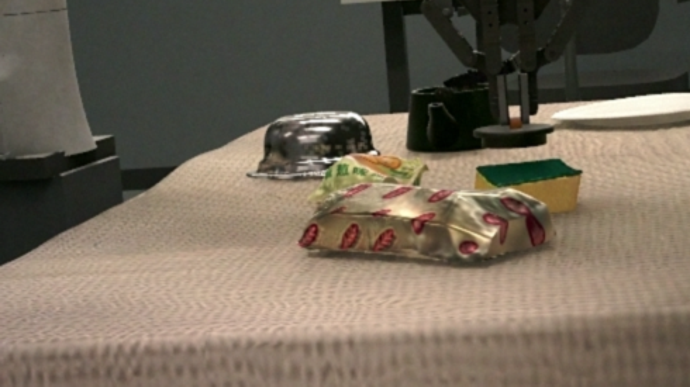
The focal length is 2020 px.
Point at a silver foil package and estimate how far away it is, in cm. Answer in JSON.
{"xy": [445, 214], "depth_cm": 126.7}
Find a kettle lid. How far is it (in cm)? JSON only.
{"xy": [538, 138], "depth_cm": 146.7}
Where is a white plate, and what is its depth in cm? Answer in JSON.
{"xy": [678, 106], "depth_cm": 204.5}
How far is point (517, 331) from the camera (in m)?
1.07
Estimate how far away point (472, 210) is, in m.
1.27
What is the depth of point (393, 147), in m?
1.93
